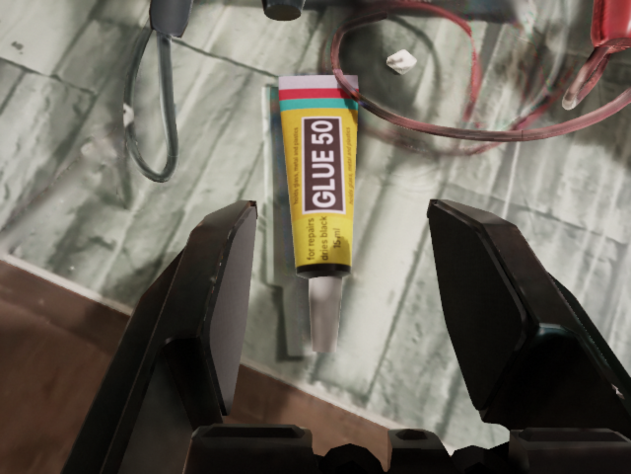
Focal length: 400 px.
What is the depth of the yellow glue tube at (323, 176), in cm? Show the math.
Physical size: about 2.5 cm
Edge pixels: (287, 178), (354, 175)
Size in the image = sqrt((354 - 287)^2 + (178 - 175)^2) = 67 px
Depth = focal length * physical size / size in the image = 400 * 2.5 / 67 = 14.9 cm
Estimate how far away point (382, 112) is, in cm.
14.5
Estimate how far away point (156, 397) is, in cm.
5.5
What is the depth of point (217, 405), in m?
0.072
